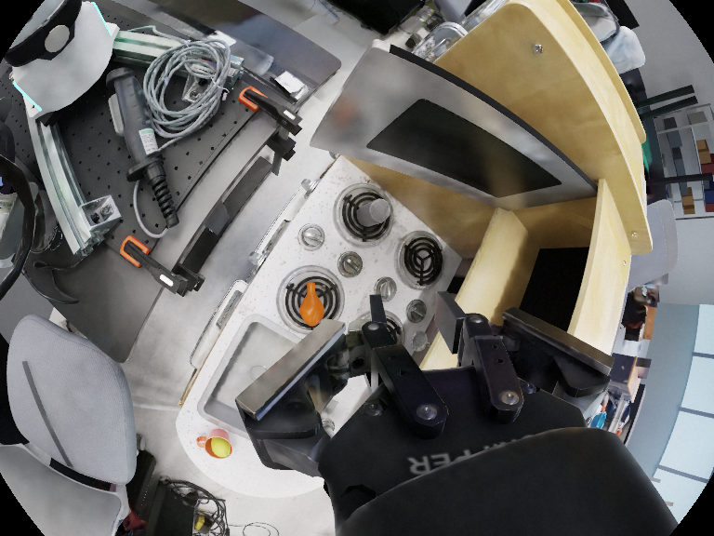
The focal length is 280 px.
Input: what depth is the orange cup at x=212, y=435 at
Output: 0.430 m
Input: Give me the direct distance from the microwave door at x=477, y=142 to pixel x=60, y=306.
Output: 0.569 m
Input: Distance from camera to pixel x=434, y=139: does it exceed 0.3 m? Yes or no?
Output: no
Input: Seen from the camera, which is farther off, the microwave door at x=477, y=142 or the coiled grey cable at x=222, y=63?
Output: the coiled grey cable
Input: Between the orange cup at x=212, y=435 and the coiled grey cable at x=222, y=63, how far is it?
Output: 0.618 m
Input: What's the depth of the chair at x=106, y=401 in this frame?
Output: 0.436 m
Input: What distance is there between the enabling switch at x=137, y=122 and pixel x=615, y=79?
Output: 0.749 m
